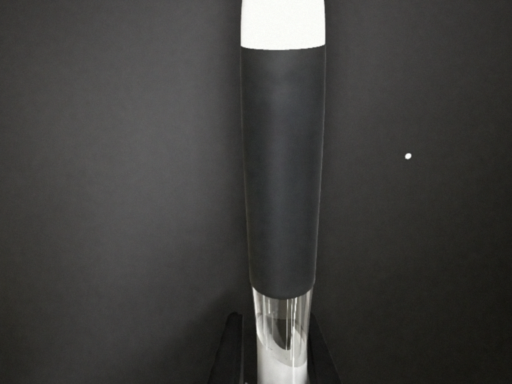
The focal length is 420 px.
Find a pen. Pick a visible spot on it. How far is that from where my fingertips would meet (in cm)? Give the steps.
Where the fingertips would meet: pixel (273, 331), depth ≈ 9.1 cm
Pen: pixel (282, 175), depth ≈ 5.3 cm
Ahead = object depth − fingertip depth = 5.3 − 9.1 = -3.8 cm
Right of the fingertips ≈ -0.1 cm
Down from the fingertips ≈ -3.2 cm
Distance = √(ahead² + right² + down²) = √((-3.8)² + (-0.1)² + (-3.2)²) = 5.0 cm
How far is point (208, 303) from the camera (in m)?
0.100
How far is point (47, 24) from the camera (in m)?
0.070
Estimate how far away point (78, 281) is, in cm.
9.5
